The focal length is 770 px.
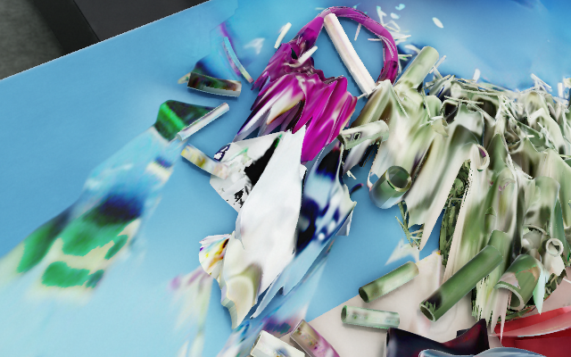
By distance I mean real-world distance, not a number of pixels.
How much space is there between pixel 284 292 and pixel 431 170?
0.223m

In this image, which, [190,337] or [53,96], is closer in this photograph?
[190,337]

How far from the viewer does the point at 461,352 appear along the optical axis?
0.783m

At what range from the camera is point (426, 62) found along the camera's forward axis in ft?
3.030

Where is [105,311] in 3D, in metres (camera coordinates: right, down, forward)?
(-0.169, 0.124, 0.725)

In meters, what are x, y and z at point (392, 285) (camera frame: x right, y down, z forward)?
(0.111, 0.110, 0.806)

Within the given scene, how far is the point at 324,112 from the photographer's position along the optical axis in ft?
2.713

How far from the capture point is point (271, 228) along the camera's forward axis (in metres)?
0.778

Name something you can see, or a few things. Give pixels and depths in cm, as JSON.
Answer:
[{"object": "white crumpled wrap", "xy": [252, 190], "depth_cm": 78.5}]

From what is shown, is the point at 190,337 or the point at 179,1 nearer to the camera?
the point at 190,337

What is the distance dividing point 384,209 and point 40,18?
111.0 centimetres

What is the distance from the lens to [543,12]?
105.1 cm

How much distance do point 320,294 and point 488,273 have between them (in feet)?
0.601

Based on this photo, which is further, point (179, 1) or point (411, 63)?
point (179, 1)

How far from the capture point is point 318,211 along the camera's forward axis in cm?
81.5

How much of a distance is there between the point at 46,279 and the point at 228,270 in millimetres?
172

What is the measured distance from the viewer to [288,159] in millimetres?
799

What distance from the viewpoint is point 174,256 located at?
765mm
